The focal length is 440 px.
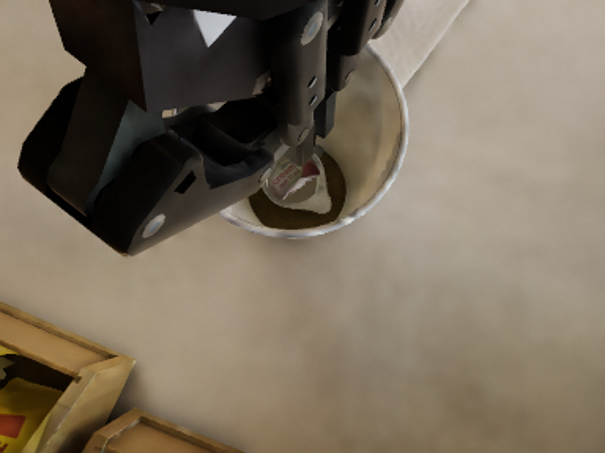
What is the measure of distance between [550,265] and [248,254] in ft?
0.616

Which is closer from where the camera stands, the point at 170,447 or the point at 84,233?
the point at 170,447

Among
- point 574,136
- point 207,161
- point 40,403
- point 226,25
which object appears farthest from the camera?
point 574,136

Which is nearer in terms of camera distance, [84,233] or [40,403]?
[40,403]

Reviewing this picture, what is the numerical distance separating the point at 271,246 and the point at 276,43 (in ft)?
0.661

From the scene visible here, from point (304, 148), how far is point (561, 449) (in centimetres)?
23.7

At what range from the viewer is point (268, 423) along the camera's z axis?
0.255 metres

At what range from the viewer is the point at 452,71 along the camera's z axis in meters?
0.291

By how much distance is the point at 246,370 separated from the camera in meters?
0.260

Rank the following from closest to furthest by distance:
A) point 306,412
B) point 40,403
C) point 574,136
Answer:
point 40,403 < point 306,412 < point 574,136

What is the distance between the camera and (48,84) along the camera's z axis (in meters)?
0.292

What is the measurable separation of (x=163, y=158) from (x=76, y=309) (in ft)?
0.741

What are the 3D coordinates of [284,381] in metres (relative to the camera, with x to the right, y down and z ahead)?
(-0.010, 0.091, 0.259)

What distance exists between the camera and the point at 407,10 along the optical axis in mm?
297

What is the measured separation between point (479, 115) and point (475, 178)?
0.142 ft

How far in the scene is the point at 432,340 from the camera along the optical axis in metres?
0.262

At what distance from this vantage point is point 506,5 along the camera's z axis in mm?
299

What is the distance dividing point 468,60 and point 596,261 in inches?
6.07

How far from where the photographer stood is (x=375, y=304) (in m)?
0.266

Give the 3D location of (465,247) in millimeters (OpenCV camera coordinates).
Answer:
(102, 13, 271)

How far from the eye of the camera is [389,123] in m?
0.179

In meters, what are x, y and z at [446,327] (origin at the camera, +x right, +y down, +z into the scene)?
(0.087, 0.061, 0.263)

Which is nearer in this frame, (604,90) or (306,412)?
(306,412)
